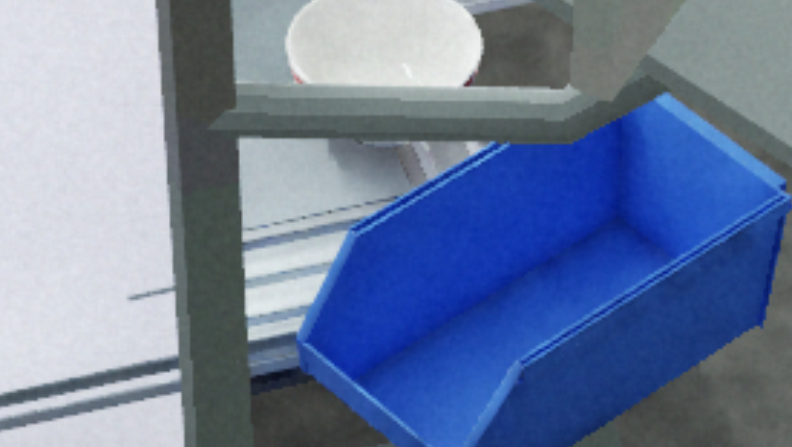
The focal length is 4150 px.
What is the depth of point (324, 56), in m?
2.471
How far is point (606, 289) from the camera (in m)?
2.379
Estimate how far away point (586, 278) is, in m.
2.384
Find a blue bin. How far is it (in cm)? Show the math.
Location: (493, 350)
Opposite edges: (354, 410), (745, 152)
Span in the image = √((745 - 354)² + (410 - 152)²) = 468 px
True span ≈ 26.3 cm
Distance = focal length × true span / span in the image = 4150 × 26.3 / 468 = 233.2 cm
